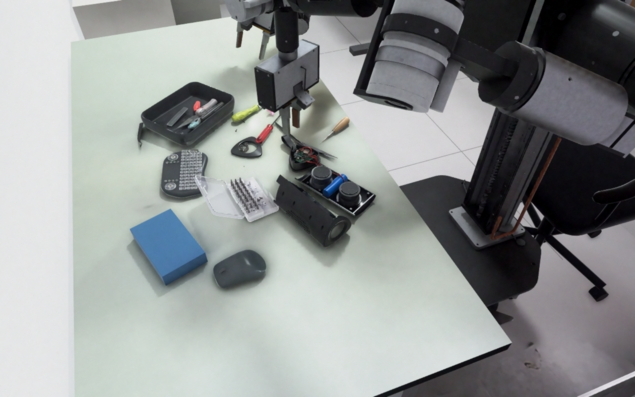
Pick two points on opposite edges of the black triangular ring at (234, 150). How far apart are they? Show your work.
True size ≈ 6.7 cm
Edge pixels: (233, 147), (261, 147)
Size in the image = 261 − 233 = 28 px
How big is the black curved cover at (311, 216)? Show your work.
True size ≈ 15.7 cm
Edge pixels: (276, 194), (342, 236)
Size in the image = √((342 − 276)² + (236 − 194)²) = 78 px
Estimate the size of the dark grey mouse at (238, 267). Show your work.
True size ≈ 9.4 cm
Edge pixels: (213, 275), (264, 260)
Size in the image = √((264 − 213)² + (275 − 260)²) = 53 px
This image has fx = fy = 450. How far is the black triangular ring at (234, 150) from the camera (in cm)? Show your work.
Depth = focal length × true size / size in the image = 450 × 6.7 / 28 = 107.7 cm
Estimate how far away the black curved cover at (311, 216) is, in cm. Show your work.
Depth = focal length × true size / size in the image = 450 × 15.7 / 78 = 90.6 cm
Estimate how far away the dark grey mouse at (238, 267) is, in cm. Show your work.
Depth = focal length × true size / size in the image = 450 × 9.4 / 53 = 79.8 cm
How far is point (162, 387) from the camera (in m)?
0.68
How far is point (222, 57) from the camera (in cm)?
136.8
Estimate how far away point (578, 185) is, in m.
1.43
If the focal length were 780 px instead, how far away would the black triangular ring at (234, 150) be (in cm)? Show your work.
Depth = focal length × true size / size in the image = 780 × 6.7 / 28 = 186.6 cm
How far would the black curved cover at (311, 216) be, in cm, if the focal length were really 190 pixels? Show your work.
Depth = focal length × true size / size in the image = 190 × 15.7 / 78 = 38.2 cm
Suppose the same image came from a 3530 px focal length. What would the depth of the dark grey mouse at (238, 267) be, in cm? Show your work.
Depth = focal length × true size / size in the image = 3530 × 9.4 / 53 = 626.1 cm
